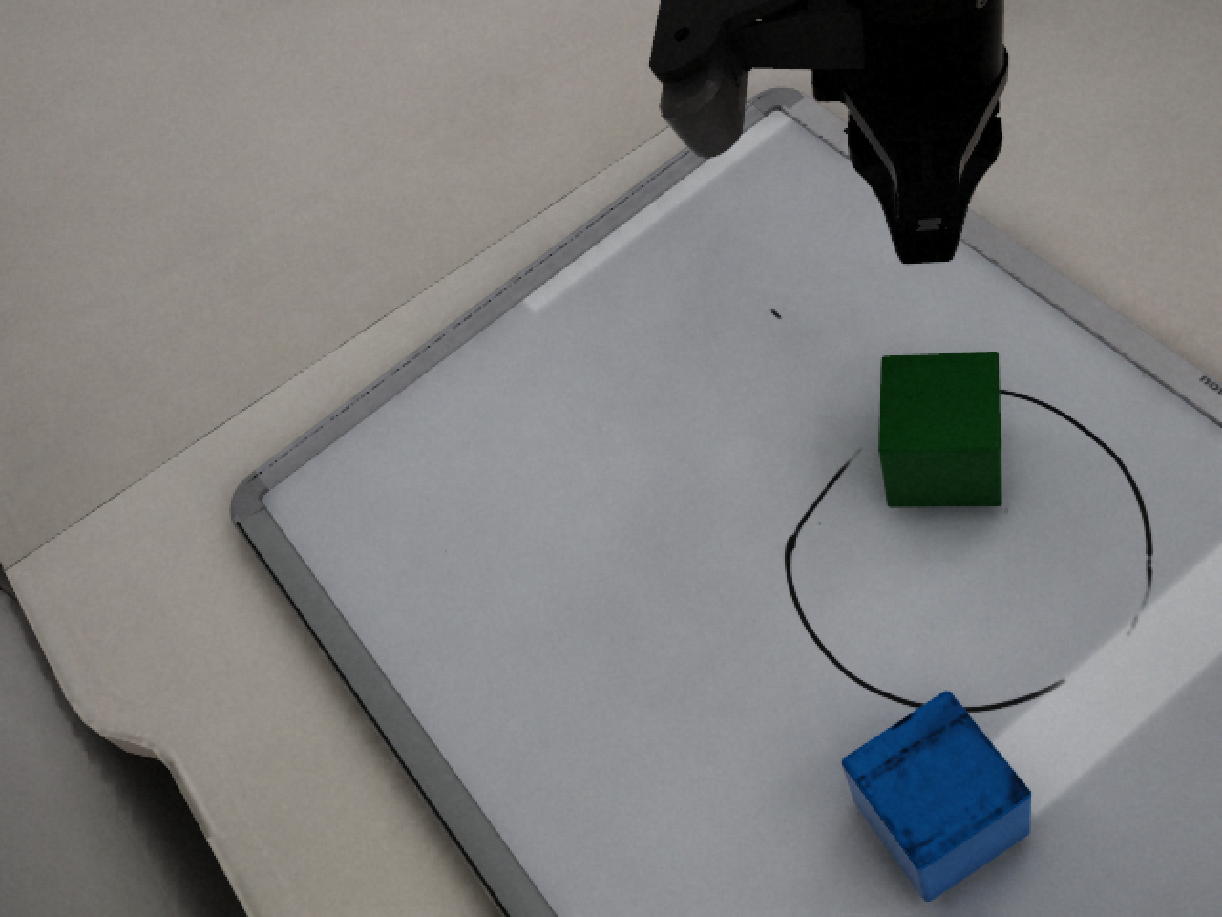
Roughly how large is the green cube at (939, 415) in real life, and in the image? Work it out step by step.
Real size ≈ 6.5 cm
Endpoints: (938, 353), (941, 505)
Apparent size = √((941 − 938)² + (505 − 353)²) = 152 px
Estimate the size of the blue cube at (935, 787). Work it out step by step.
Real size ≈ 6.4 cm
Endpoints: (893, 726), (988, 863)
Apparent size = √((988 − 893)² + (863 − 726)²) = 167 px
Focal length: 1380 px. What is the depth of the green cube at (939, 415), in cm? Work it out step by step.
Distance from the camera = focal length × real size / apparent size = 1380 × 6.5 / 152 = 59.0 cm
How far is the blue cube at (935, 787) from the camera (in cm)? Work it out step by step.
Distance from the camera = focal length × real size / apparent size = 1380 × 6.4 / 167 = 52.9 cm
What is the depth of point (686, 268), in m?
0.70
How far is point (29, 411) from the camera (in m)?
0.78
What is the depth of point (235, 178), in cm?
84.1
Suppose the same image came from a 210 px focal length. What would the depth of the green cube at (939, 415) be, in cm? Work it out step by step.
Distance from the camera = focal length × real size / apparent size = 210 × 6.5 / 152 = 9.0 cm
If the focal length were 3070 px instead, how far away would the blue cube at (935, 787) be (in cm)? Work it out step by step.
Distance from the camera = focal length × real size / apparent size = 3070 × 6.4 / 167 = 117.7 cm
